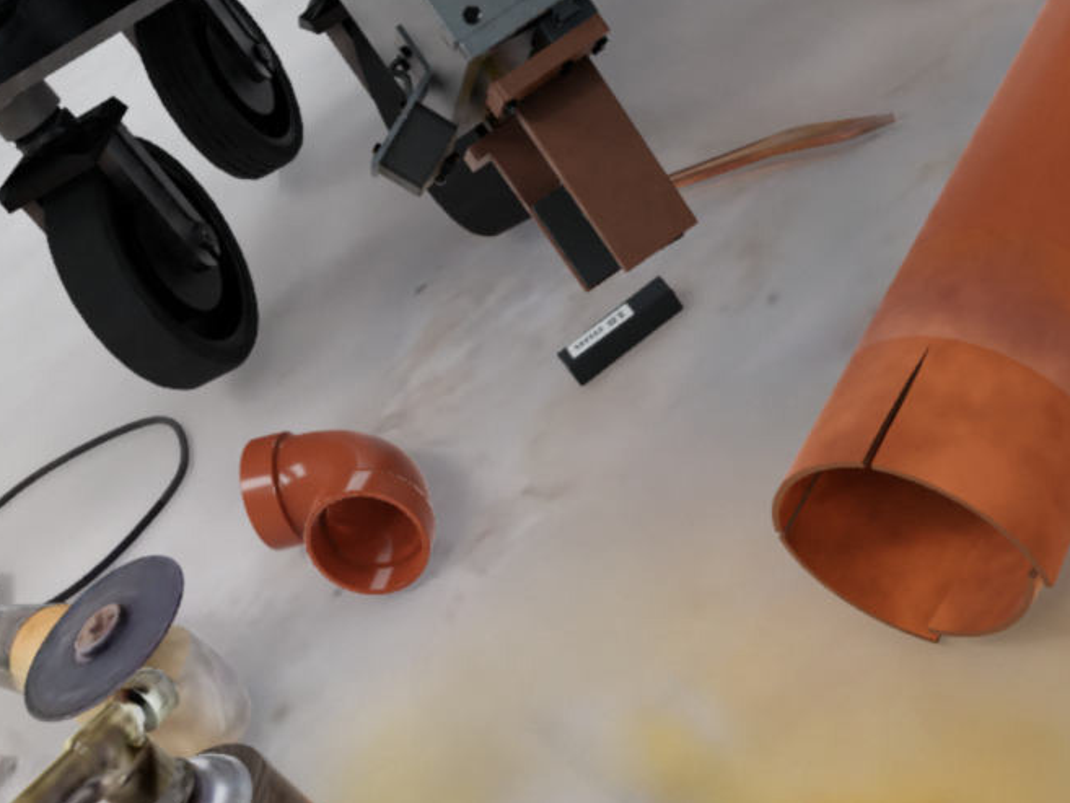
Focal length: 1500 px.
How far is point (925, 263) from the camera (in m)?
0.607
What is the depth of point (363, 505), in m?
0.899
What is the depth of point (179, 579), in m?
0.767
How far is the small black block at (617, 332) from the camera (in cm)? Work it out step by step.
Real span ~ 7.6 cm
Endpoints: (568, 371), (672, 291)
Apparent span = sqrt((672 - 568)**2 + (371 - 291)**2) = 131 px
Distance = focal length * real span / apparent span = 1500 * 7.6 / 131 = 87.0 cm
